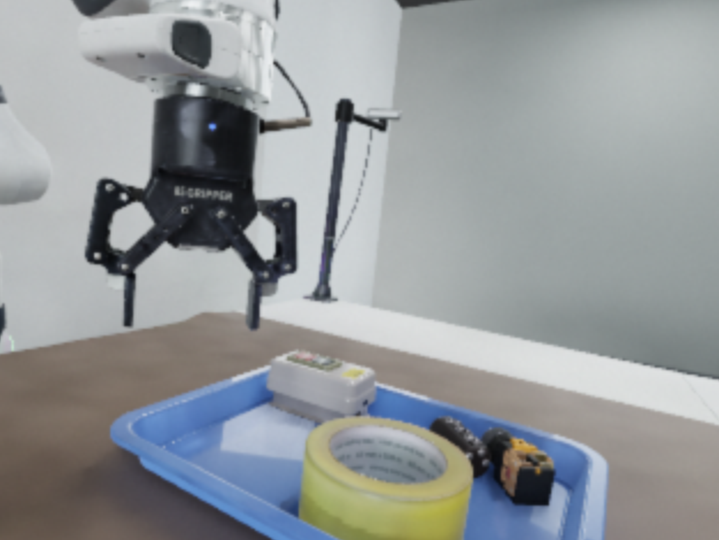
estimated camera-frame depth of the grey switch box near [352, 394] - 44.6 cm
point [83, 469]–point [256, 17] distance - 35.0 cm
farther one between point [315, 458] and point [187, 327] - Point [187, 327]
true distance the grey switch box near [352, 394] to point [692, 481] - 32.3 cm
